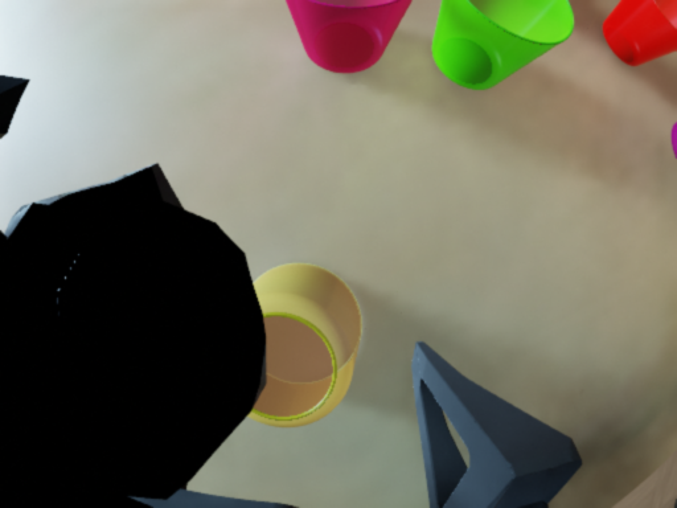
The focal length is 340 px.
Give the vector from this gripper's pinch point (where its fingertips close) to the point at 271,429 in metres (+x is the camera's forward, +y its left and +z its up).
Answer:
(0.076, 0.033, -0.078)

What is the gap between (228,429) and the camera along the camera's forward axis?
16mm

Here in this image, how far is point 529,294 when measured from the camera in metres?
0.210

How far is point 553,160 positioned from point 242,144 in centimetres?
22.1

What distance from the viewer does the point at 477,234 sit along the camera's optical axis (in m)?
0.210

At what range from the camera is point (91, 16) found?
205 millimetres

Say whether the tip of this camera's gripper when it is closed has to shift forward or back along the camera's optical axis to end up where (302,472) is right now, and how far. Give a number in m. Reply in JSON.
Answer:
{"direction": "forward", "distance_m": 0.076}

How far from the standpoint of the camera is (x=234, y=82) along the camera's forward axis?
0.680ft

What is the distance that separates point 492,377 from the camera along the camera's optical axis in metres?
0.209

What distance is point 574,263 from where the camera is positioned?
0.211 metres

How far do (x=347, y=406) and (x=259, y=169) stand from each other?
0.162m

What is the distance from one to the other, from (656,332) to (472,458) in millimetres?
301

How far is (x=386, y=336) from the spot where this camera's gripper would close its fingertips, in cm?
9.0

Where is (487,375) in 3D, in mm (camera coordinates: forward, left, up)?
(209, -102, -83)

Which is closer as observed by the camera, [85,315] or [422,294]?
[85,315]

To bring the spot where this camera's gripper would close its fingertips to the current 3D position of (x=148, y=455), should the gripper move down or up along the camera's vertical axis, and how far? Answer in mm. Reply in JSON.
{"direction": "up", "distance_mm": 26}

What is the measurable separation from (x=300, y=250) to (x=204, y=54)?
0.162 metres

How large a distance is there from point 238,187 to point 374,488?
23.0cm

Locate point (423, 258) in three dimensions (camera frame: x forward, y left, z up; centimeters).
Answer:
(20.9, -5.3, -0.3)

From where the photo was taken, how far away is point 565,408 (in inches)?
8.27

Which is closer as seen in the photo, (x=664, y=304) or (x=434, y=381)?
(x=434, y=381)

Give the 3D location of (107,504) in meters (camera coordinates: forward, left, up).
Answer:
(0.010, 0.011, -0.012)

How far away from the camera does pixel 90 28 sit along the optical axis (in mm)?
205

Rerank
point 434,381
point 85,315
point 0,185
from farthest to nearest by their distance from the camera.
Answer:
point 0,185, point 434,381, point 85,315

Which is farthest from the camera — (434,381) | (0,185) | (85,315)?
(0,185)

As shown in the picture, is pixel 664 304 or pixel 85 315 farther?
pixel 664 304

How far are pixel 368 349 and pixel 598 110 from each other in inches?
10.73
